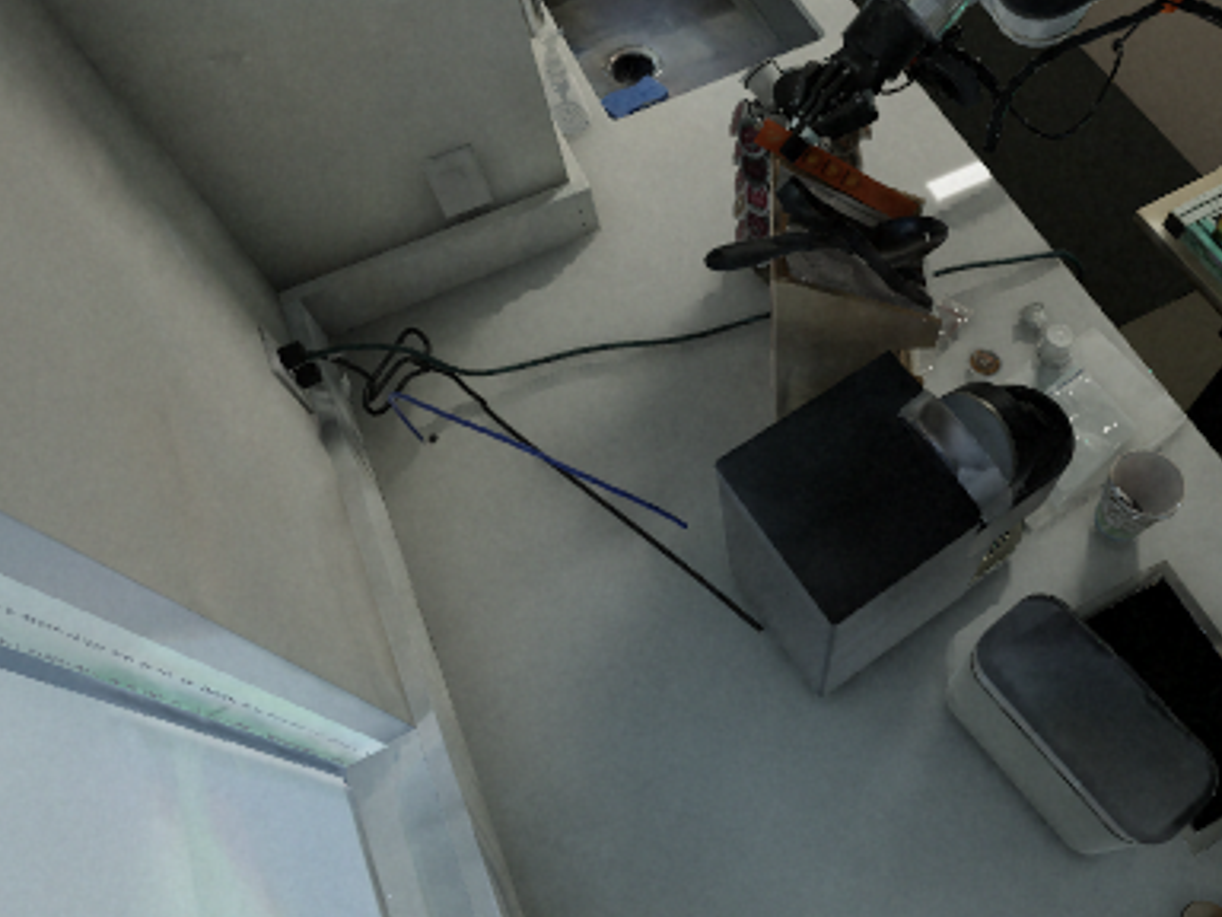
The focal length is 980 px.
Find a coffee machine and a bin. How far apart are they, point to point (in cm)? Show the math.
Coffee machine: pixel (918, 501), depth: about 94.6 cm
Bin: pixel (1080, 756), depth: about 93.5 cm
Offset across the image: about 28.6 cm
Depth offset = 94.6 - 93.5 = 1.1 cm
Straight-line distance = sqrt(offset across the image^2 + depth offset^2) = sqrt(28.6^2 + 1.1^2) = 28.6 cm
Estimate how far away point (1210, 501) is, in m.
1.284
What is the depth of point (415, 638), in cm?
114.3
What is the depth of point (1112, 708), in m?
0.956
